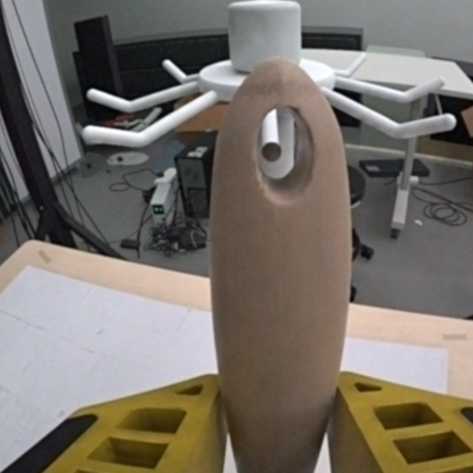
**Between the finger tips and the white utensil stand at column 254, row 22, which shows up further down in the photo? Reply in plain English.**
The finger tips are further down in the photo.

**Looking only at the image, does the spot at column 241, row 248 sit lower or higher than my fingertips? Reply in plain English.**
In the image, the spot at column 241, row 248 appears higher than the fingertips.

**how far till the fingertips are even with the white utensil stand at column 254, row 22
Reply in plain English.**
The axial distance from the jaws to the white utensil stand at column 254, row 22 is 3.6 centimeters.

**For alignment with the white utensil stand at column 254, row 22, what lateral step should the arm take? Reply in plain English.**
The left/right displacement of the white utensil stand at column 254, row 22 relative to the tool tip is 0.8 centimeters left.

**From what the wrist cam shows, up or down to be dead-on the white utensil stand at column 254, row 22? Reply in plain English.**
Going by the hand-eye camera, the hand must shift toward the white utensil stand at column 254, row 22 up.

